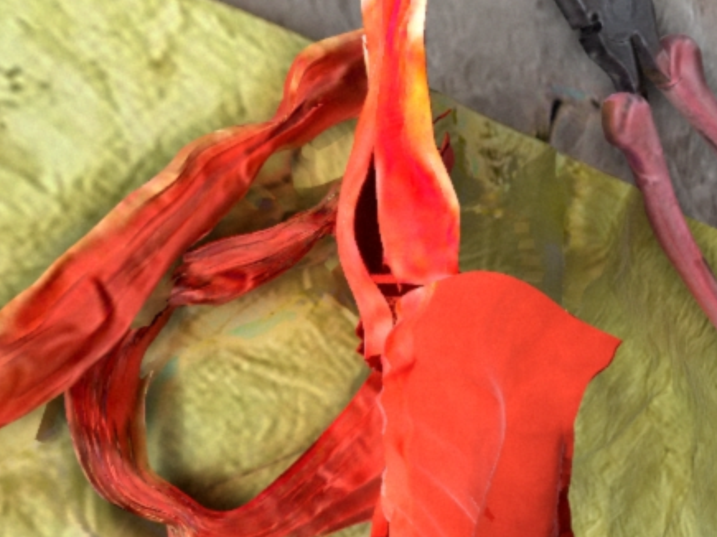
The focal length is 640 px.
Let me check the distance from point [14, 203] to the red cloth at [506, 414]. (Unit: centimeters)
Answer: 12.3 cm
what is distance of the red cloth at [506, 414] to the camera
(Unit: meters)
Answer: 0.081 m
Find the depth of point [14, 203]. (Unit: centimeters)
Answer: 15.7 cm
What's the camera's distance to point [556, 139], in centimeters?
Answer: 23.2 cm
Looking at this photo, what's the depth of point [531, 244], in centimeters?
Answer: 22.1 cm
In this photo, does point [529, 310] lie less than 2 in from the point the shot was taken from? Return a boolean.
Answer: false
